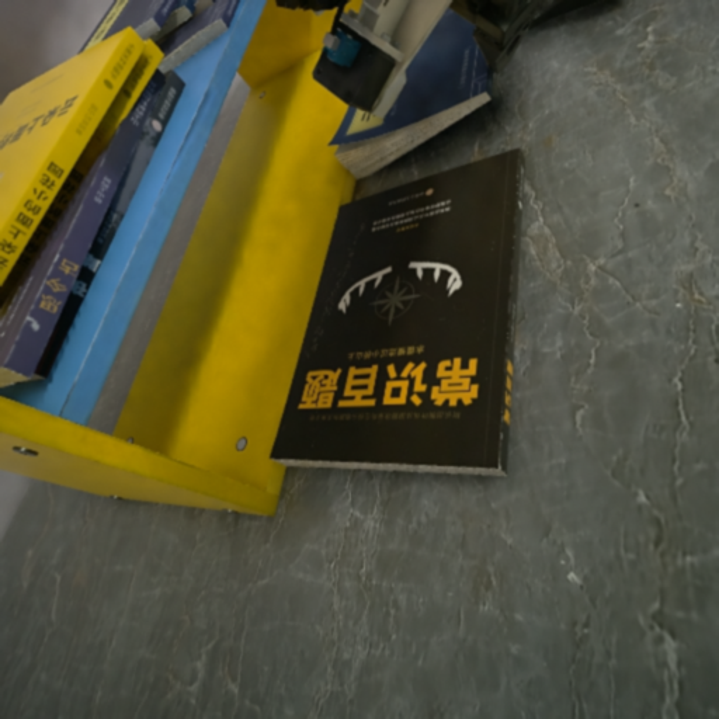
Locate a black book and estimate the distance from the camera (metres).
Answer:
(445, 374), 0.271 metres

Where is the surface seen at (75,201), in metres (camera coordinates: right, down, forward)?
(-0.147, -0.081, 0.256)

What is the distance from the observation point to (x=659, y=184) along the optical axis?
0.874ft

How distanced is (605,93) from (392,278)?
17.8cm

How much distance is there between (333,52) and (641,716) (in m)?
0.31

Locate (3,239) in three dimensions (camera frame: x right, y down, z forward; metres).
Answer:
(-0.161, -0.054, 0.224)

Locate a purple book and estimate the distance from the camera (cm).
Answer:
(35,323), 22.0 cm

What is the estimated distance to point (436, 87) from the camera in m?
0.37

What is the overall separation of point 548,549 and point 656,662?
5.2cm

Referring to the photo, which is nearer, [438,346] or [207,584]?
[438,346]

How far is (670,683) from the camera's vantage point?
0.18 m

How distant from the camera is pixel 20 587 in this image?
429 millimetres

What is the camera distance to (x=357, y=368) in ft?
1.01

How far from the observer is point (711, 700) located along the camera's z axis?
170 mm

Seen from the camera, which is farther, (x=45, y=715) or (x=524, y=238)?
(x=45, y=715)

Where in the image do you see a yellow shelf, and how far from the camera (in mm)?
(236,266), 444 mm

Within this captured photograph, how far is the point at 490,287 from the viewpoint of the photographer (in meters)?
0.28

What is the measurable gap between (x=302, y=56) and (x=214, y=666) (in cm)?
59.2

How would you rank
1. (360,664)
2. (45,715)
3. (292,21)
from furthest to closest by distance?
(292,21) > (45,715) > (360,664)

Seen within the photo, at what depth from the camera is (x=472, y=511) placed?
24.3 centimetres
